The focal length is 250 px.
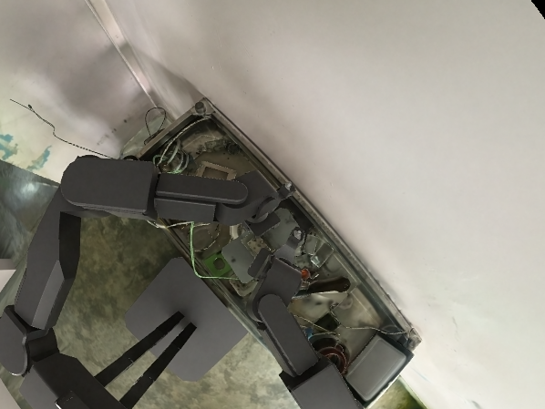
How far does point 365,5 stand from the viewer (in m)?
0.169

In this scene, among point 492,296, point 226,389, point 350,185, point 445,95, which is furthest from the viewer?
point 226,389

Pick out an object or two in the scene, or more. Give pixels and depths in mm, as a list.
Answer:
- grey coiled cable (169, 164): 738 mm
- grey metal plate (235, 250): 616 mm
- grey rectangular box (373, 382): 543 mm

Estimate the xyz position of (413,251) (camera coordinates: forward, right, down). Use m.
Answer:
(0.406, 0.257, 0.079)

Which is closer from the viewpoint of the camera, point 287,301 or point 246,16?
point 246,16

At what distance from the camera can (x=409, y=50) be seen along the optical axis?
173 millimetres

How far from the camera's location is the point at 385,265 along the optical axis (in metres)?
0.551

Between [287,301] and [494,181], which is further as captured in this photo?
[287,301]

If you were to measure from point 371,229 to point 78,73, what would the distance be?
136.5cm

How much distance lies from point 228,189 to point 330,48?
0.261 meters

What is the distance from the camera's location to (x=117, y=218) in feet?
5.126

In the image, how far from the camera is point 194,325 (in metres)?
1.253

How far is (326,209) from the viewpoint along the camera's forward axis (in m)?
0.640

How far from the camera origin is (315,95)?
33.8 cm

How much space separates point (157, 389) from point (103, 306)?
742 mm

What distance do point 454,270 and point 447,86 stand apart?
28.8 cm

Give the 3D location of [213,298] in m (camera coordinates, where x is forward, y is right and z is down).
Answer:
(1.296, -0.318, 0.516)

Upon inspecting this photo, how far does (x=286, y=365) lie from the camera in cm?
35.2
